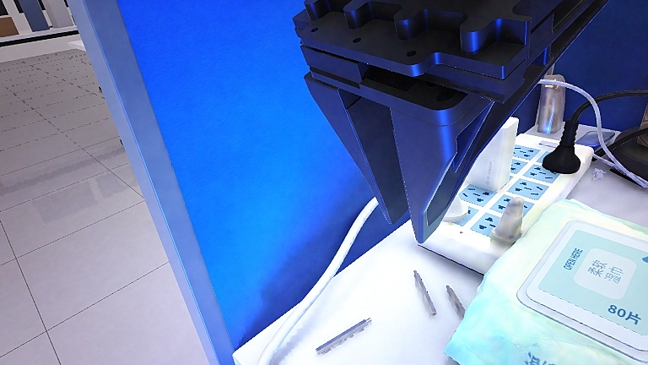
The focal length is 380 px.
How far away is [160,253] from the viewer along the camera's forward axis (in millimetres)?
1609

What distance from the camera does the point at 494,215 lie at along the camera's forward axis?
1.183 ft

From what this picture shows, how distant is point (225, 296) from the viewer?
0.271 meters

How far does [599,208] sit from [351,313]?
29.8 centimetres

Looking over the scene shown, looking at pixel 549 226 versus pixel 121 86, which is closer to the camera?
pixel 121 86

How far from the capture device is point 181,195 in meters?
0.222

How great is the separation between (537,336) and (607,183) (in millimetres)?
308

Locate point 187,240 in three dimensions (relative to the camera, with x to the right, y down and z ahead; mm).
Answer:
(-85, 36, 234)

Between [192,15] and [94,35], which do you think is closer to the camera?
[94,35]

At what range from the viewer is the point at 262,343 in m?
0.298

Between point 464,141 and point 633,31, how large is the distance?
1.807 ft

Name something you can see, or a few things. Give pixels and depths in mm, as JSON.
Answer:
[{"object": "metal spacer", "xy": [321, 348], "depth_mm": 283}, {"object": "black plug", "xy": [553, 160], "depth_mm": 417}]

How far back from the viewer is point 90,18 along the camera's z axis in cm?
16.6

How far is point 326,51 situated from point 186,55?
0.379ft

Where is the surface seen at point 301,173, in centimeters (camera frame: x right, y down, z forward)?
(-1.7, -0.7, 28.4)

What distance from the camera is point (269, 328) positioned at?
0.310 meters

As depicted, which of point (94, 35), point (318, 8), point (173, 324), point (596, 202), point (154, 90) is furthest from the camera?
point (173, 324)

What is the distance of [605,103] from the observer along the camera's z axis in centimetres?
55.7
